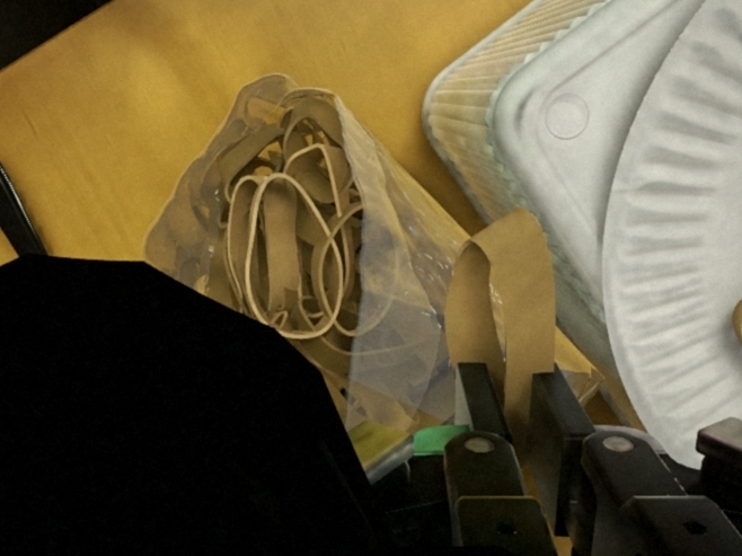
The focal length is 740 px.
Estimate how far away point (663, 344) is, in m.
0.23
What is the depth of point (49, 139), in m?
0.38
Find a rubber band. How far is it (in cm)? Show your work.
Location: (528, 328)
Edges: (446, 338), (554, 338)
Size in pixels = 554 - 446 = 108 px
Actual size: about 2.5 cm
Depth = focal length * actual size / size in pixels = 740 * 2.5 / 108 = 17.1 cm
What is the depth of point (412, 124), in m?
0.37
